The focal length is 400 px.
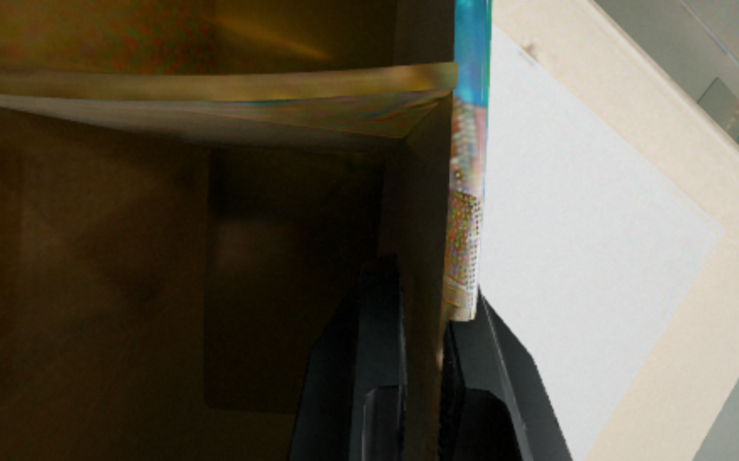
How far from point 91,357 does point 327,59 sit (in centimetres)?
16.6

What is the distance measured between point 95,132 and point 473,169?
0.120 meters

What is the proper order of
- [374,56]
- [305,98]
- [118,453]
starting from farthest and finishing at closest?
1. [374,56]
2. [118,453]
3. [305,98]

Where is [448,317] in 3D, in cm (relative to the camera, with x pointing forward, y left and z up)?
(6.5, -1.3, -1.4)

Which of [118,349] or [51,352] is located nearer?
[51,352]

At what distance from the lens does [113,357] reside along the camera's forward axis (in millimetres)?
144

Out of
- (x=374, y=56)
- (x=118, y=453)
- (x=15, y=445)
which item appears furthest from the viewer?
(x=374, y=56)

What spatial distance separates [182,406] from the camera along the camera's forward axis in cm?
20.4

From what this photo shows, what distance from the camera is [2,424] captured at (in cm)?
10.0

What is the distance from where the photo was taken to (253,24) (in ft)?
0.685

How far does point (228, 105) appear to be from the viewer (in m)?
0.066

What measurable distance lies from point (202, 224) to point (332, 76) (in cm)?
17.6

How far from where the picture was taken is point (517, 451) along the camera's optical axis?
0.150 ft

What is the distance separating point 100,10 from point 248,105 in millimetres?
96

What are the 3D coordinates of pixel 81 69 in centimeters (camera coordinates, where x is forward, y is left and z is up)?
(11.8, 8.3, 4.6)

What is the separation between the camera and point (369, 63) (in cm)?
20.9

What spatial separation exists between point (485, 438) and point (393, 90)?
0.053m

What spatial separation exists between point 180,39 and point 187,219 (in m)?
0.081

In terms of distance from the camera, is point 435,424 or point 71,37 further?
point 71,37

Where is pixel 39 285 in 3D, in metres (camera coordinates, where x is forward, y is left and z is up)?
(0.108, 0.086, -0.014)

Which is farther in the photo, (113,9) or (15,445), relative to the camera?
(113,9)

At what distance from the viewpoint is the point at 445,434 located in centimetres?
6.1

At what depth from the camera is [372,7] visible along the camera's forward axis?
20.6cm
